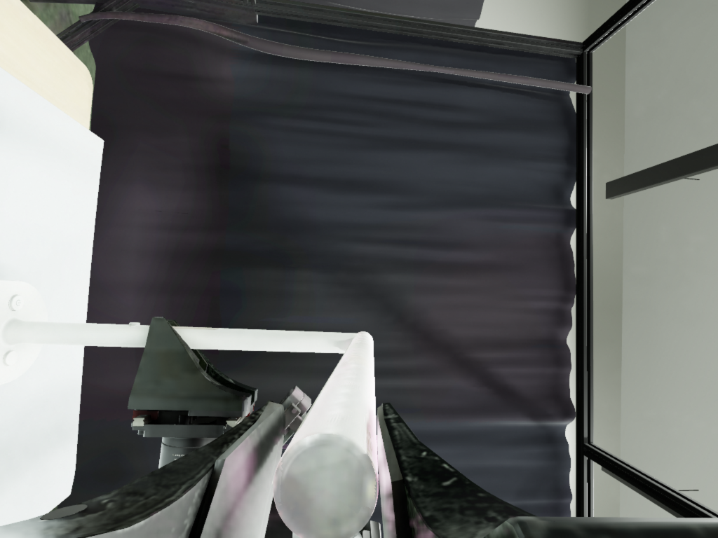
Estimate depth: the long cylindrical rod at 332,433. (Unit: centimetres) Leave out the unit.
8.7
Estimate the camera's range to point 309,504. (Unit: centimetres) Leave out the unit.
8.6
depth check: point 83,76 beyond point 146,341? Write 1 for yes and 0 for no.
1
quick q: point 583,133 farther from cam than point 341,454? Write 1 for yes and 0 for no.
1
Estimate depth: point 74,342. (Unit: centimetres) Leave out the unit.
35.3
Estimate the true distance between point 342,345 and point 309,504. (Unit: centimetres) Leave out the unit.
29.9
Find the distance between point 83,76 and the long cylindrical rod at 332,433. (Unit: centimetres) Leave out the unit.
65.1
